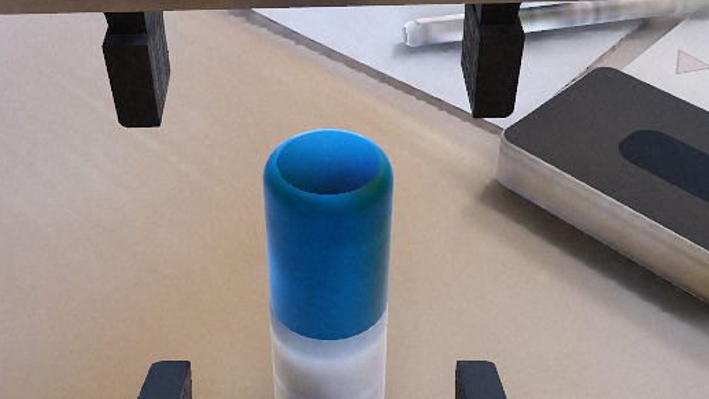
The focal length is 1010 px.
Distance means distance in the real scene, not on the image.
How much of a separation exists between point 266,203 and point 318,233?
0.013 meters

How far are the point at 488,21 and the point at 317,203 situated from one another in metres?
0.047

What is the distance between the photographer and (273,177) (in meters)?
0.195

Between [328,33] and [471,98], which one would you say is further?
[328,33]

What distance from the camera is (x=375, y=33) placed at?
0.384 metres

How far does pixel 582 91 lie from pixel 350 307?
0.505ft

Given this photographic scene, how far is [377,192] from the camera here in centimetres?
19.3

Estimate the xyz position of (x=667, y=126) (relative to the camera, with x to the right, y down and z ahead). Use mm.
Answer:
(97, -23, 314)

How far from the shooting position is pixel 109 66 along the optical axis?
0.553ft

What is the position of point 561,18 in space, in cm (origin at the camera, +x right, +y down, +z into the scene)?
(7.8, -6.8, 38.0)

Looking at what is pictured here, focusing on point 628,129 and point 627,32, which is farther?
point 627,32

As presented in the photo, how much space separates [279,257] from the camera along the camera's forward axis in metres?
0.203

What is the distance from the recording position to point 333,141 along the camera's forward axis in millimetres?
202

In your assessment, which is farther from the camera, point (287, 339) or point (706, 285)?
point (706, 285)

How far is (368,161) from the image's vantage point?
0.649 ft

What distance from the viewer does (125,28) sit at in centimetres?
16.8

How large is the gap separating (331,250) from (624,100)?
0.164 m

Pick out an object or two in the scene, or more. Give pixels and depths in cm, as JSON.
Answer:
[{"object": "small dark box", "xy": [690, 224], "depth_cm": 28.0}]
